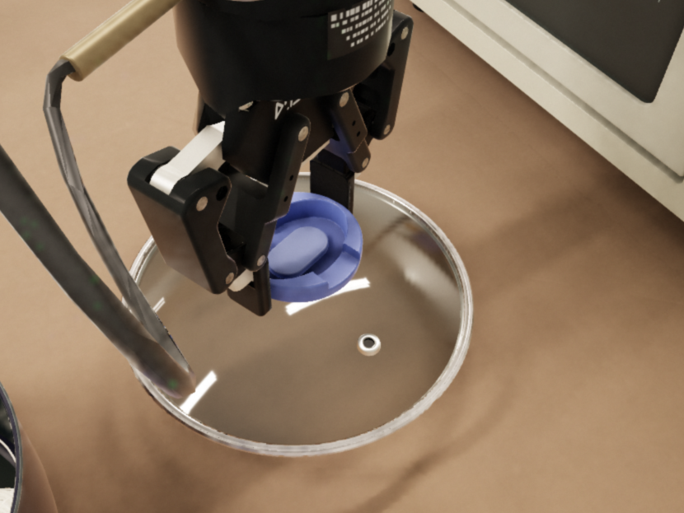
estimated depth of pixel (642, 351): 42.7 cm.
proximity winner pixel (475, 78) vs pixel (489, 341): Pixel (489, 341).
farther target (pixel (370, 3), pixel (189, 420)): Pixel (189, 420).
